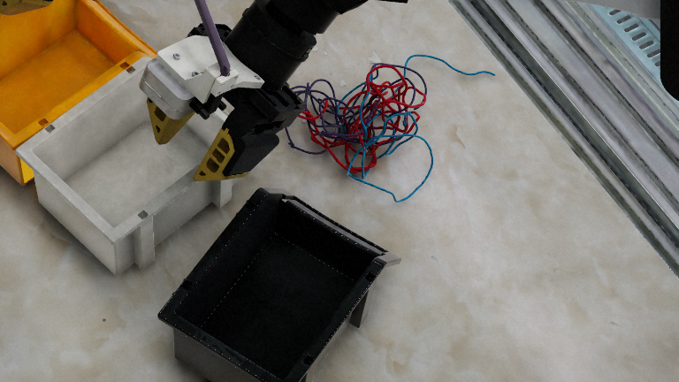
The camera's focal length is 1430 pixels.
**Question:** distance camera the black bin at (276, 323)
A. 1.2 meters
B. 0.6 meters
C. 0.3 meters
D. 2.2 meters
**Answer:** A. 1.2 meters

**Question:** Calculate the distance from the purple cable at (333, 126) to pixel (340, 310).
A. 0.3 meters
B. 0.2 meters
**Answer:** B. 0.2 meters

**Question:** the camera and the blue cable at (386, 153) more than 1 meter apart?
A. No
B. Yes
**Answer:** B. Yes

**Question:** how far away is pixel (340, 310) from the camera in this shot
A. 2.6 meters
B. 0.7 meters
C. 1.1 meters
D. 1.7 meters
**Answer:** C. 1.1 meters

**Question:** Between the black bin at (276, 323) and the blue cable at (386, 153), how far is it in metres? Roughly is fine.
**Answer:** 0.2 meters.

